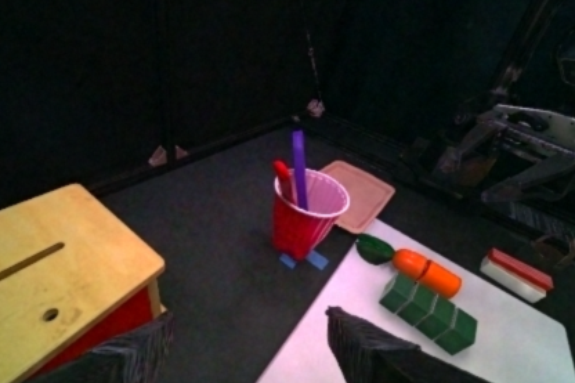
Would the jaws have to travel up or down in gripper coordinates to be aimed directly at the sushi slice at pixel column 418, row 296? Down
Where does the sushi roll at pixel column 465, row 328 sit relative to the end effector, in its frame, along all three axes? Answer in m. 0.237 meters right; 0.148 meters down; 0.155 meters forward
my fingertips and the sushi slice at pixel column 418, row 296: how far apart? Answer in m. 0.301 meters
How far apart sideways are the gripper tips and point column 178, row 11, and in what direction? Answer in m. 0.112 meters left
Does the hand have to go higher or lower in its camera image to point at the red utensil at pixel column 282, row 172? Up
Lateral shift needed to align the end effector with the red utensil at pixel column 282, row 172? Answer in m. 0.028 meters right
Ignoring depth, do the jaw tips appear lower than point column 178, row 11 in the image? Yes
